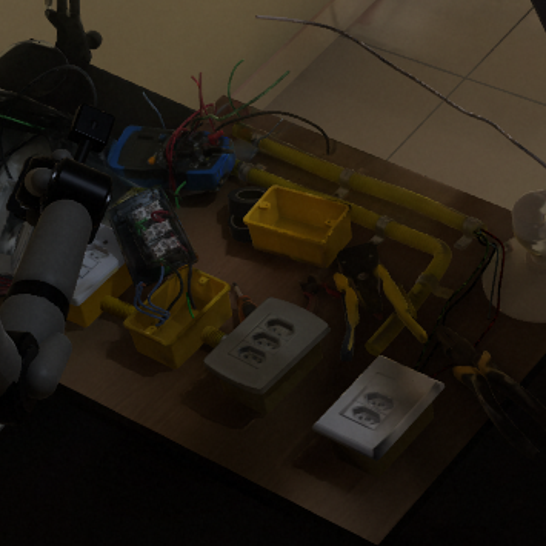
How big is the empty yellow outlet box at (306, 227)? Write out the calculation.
Real size ≈ 11.9 cm
Edges: (247, 212), (350, 239)
Apparent size = √((350 − 247)² + (239 − 212)²) = 106 px
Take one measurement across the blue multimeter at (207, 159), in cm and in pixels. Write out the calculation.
Real size ≈ 8.1 cm
Edges: (169, 159), (236, 159)
Apparent size = 236 − 169 = 67 px
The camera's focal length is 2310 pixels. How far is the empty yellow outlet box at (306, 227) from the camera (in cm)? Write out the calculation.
Depth = focal length × real size ÷ apparent size = 2310 × 11.9 ÷ 106 = 259.3 cm
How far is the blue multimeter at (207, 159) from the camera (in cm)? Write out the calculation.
Depth = focal length × real size ÷ apparent size = 2310 × 8.1 ÷ 67 = 279.3 cm
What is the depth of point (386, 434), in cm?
230.5
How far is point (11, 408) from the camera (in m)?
2.115
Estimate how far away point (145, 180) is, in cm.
267.1
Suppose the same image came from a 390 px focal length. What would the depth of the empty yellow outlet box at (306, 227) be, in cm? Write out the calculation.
Depth = focal length × real size ÷ apparent size = 390 × 11.9 ÷ 106 = 43.8 cm
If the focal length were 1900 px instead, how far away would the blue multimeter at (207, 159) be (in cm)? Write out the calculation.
Depth = focal length × real size ÷ apparent size = 1900 × 8.1 ÷ 67 = 229.7 cm
